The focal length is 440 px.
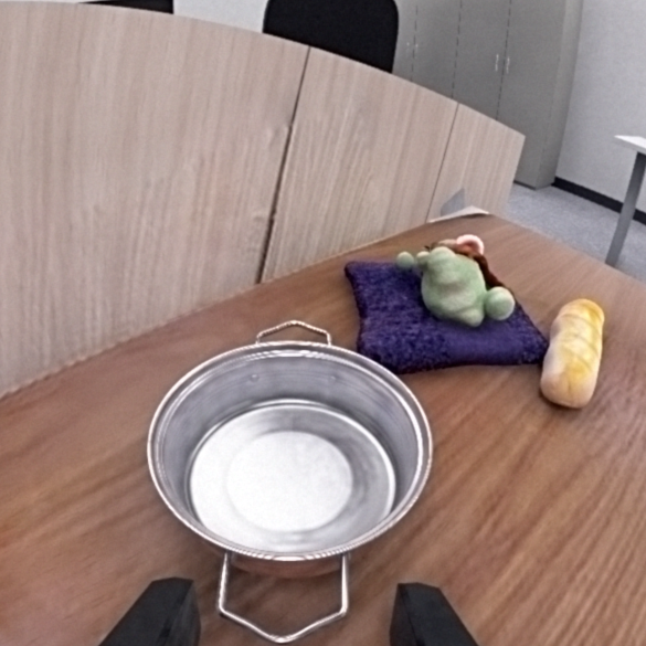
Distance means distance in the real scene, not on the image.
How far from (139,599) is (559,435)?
19.1cm

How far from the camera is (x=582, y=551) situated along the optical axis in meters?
0.136

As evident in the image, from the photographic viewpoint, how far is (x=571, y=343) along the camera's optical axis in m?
0.206

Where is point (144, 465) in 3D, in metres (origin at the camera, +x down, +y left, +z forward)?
(0.059, 0.075, 0.168)

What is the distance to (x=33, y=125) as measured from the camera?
0.506 feet

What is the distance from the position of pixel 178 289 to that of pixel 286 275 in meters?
0.081

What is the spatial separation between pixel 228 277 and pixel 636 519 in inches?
10.39

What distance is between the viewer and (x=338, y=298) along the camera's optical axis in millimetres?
282

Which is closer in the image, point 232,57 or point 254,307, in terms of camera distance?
point 232,57

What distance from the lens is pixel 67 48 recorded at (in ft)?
0.482

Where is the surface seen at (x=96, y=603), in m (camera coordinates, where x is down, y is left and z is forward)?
(0.095, 0.078, 0.115)

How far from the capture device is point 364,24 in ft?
3.907

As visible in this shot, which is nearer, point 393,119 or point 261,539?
point 261,539

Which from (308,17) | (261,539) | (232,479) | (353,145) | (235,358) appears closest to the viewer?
(261,539)

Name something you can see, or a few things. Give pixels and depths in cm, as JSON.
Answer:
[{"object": "yellow toy bread", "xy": [570, 373], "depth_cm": 19.2}, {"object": "green plush toy", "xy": [464, 302], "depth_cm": 22.4}, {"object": "silver pot", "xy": [287, 470], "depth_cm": 16.8}]

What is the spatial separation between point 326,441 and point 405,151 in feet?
0.837

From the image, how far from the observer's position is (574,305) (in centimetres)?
24.2

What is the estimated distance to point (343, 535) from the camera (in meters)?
0.145
